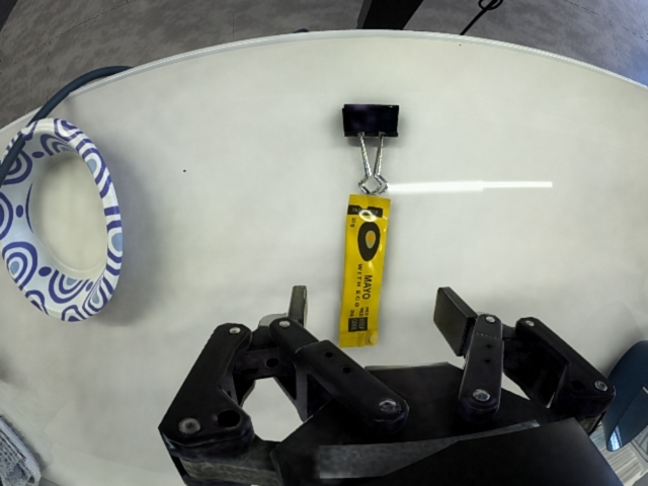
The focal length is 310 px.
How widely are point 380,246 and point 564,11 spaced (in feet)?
5.370

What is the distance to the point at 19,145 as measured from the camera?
0.451ft

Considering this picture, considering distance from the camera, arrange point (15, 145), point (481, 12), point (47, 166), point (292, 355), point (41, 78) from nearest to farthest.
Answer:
point (292, 355)
point (15, 145)
point (47, 166)
point (481, 12)
point (41, 78)

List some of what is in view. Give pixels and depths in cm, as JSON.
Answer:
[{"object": "binder clip", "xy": [368, 119], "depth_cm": 17.3}, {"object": "yellow condiment packet", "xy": [367, 221], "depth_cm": 19.6}]

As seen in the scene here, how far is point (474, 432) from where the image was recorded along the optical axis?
0.208ft

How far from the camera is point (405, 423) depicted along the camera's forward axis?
0.069 metres

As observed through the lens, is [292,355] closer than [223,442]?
No

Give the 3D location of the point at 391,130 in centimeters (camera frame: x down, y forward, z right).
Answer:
(-6.8, 17.7, 4.1)

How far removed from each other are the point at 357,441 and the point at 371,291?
0.468ft

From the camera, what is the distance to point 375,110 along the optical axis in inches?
6.66

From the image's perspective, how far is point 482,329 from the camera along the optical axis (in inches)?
4.34

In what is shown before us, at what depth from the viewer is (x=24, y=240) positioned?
178 millimetres

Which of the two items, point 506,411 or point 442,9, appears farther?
point 442,9

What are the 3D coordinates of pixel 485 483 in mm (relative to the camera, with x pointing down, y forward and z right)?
(33, 29, 22)

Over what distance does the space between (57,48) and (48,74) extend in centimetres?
12.6

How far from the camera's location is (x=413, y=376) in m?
0.090

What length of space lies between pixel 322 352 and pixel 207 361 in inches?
1.45

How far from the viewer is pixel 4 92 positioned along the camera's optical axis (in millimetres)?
842
